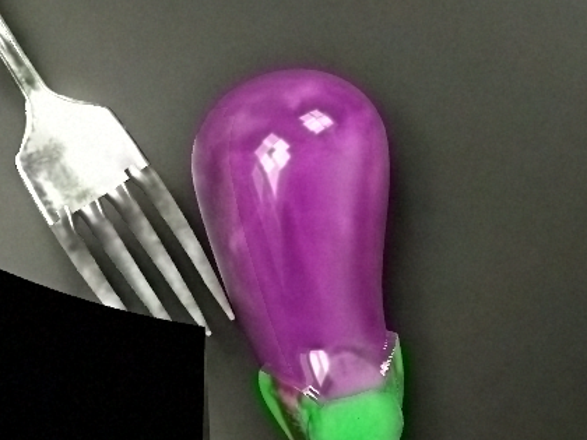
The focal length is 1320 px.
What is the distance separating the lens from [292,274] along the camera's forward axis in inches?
9.71

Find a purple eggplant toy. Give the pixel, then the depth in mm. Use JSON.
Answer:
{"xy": [295, 200], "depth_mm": 245}

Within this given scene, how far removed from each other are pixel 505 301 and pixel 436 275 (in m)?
0.015

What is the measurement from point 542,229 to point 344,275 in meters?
0.055

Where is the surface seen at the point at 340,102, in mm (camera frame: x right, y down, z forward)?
(9, -23, 251)

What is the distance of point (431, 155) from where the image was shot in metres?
0.283

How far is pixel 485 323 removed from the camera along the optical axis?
0.905 ft

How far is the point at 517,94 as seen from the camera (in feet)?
0.941

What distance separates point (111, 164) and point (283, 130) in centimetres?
5.1

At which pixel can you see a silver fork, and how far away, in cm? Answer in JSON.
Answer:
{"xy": [77, 171], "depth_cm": 28.1}

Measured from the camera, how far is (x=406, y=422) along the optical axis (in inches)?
10.68

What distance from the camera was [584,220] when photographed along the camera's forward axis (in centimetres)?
28.1

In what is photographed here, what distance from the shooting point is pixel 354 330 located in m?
0.250

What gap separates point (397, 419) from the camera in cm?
24.9

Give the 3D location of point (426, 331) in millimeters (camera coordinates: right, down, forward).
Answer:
(28, 23, 275)
